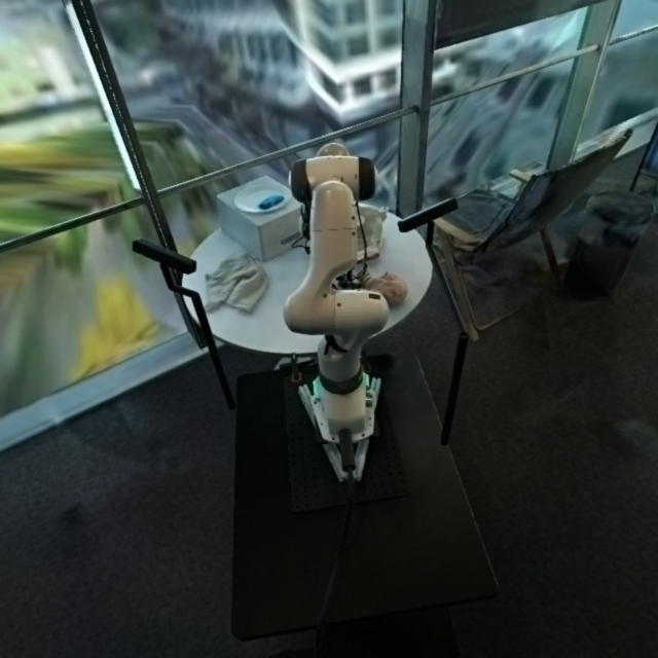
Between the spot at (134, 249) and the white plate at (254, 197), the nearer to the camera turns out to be the spot at (134, 249).
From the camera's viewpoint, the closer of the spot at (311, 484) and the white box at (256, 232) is the spot at (311, 484).
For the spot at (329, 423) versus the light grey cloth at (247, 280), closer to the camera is the spot at (329, 423).
